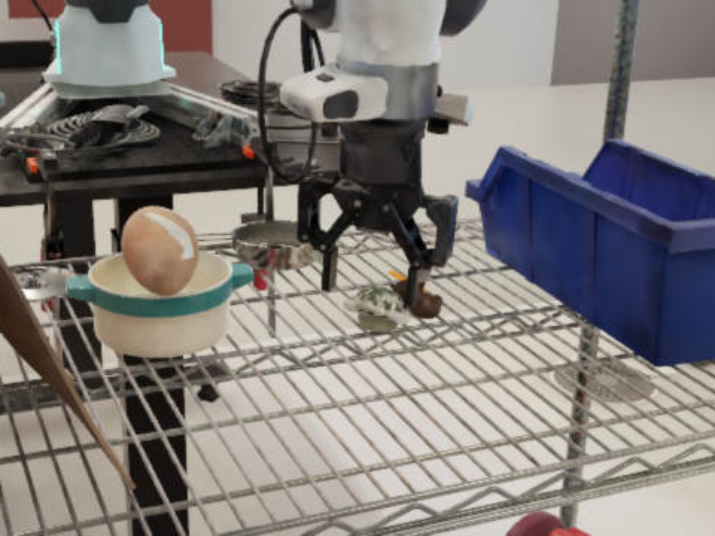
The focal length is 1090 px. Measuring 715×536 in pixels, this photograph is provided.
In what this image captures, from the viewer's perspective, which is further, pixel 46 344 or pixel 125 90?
pixel 125 90

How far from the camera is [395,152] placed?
36.40 inches

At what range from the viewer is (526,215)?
1094 millimetres

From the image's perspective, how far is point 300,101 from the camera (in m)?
0.886

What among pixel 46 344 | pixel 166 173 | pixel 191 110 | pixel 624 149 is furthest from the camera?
pixel 191 110

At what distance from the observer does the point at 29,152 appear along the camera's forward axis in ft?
4.382

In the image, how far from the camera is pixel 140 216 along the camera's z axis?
36.22 inches

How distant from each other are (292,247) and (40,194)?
1.089 ft

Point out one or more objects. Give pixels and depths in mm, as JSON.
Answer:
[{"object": "cream container", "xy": [139, 323], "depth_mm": 902}, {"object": "blue plastic bin", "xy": [635, 279], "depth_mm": 935}, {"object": "flat dark box", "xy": [3, 37], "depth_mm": 2013}, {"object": "brown ovoid", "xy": [166, 240], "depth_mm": 890}, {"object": "silver pot", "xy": [274, 240], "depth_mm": 1207}, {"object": "turtle toy", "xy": [380, 317], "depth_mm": 983}]

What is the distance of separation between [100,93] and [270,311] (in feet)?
1.368

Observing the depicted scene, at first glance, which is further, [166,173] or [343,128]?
[166,173]

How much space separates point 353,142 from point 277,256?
23.0 centimetres

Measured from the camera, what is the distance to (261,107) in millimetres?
901

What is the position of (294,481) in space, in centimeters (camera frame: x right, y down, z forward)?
(-4.4, 14.7, 74.9)

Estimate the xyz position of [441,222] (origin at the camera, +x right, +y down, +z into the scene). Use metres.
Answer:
(0.073, -0.039, 0.947)

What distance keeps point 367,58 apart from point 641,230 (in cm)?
26.4

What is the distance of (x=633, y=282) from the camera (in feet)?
3.078

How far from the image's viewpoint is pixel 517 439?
0.818 metres
